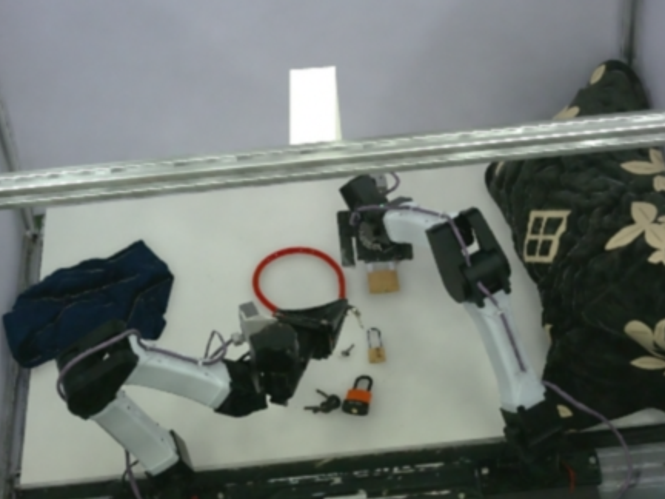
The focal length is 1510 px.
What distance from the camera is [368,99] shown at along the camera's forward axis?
2940mm

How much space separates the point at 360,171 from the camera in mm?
1654

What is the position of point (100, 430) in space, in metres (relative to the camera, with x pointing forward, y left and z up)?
(2.634, 0.405, -0.316)

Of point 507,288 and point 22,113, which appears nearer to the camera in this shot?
point 507,288

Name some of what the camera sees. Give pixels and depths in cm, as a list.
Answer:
- red cable lock [333,264]: 287.6 cm
- orange padlock [362,398]: 262.0 cm

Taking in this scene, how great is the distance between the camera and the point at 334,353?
2.727 meters

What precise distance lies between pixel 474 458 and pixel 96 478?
643mm

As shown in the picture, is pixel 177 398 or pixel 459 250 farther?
pixel 177 398

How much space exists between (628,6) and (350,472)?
1.003 m

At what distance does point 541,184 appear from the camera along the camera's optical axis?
273.0 cm

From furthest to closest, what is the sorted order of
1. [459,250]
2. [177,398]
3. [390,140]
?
1. [177,398]
2. [459,250]
3. [390,140]

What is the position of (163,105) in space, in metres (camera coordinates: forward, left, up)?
(2.913, 0.326, 0.278)

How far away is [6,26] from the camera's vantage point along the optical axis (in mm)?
2761

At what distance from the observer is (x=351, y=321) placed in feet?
9.128

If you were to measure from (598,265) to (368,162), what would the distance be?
94.4 cm

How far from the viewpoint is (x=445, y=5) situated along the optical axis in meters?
2.800

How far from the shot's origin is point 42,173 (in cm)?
165.2

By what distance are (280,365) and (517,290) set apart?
66.6 cm
